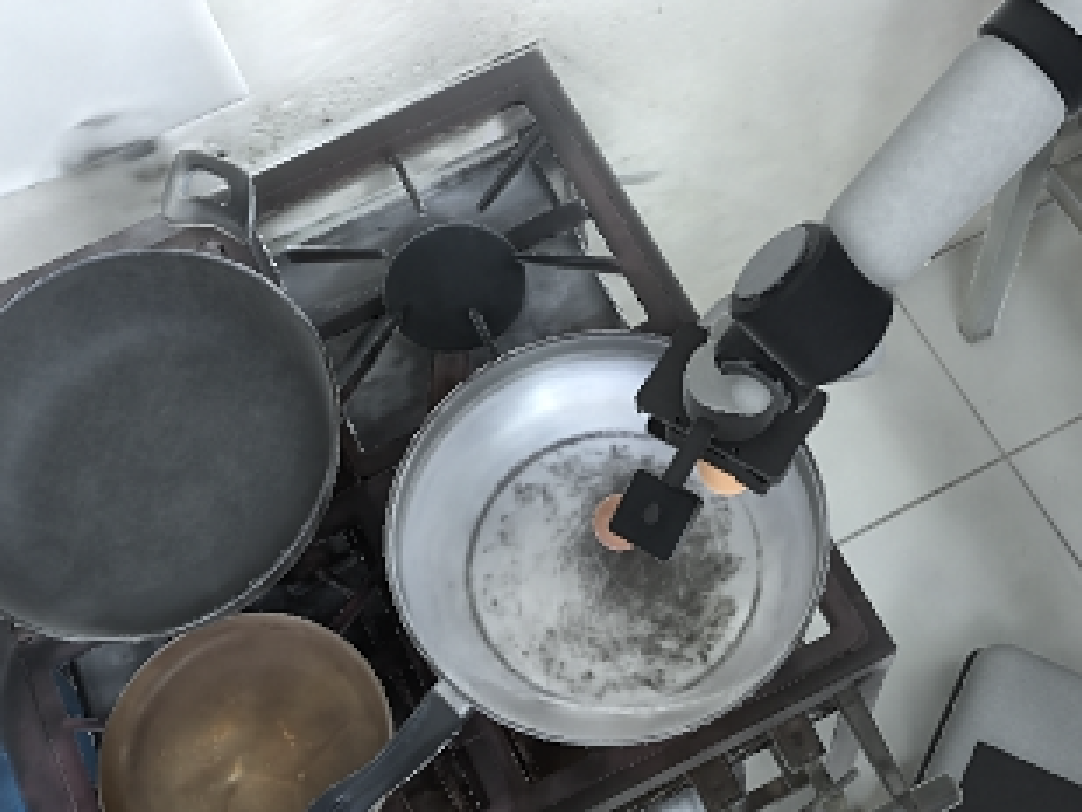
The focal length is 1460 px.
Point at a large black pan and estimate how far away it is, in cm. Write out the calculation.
Location: (110, 432)
Edge pixels: (129, 249), (129, 643)
Size in pixels = 643 - 249 = 394 px
Real size ≈ 31.2 cm
Distance = focal length · real size / size in pixels = 1460 · 31.2 / 394 = 115.6 cm
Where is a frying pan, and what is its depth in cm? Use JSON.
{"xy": [243, 698], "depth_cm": 112.8}
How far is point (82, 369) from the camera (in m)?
1.213
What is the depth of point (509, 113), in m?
1.339
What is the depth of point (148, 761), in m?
1.112
